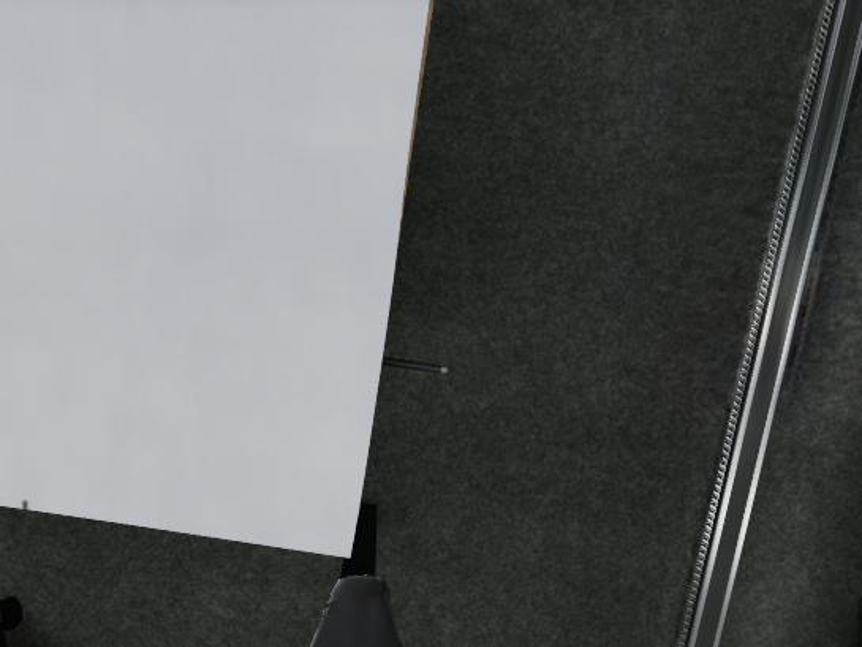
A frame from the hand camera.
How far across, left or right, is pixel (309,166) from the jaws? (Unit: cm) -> left 4 centimetres
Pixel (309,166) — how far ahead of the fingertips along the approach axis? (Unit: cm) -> 32 centimetres
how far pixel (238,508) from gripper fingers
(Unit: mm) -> 302 millimetres
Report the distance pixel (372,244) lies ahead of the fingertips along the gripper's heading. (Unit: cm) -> 29 centimetres
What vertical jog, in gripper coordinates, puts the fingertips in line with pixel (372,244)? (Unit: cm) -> down 4 centimetres
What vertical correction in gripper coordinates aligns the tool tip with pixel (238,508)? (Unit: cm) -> down 19 centimetres
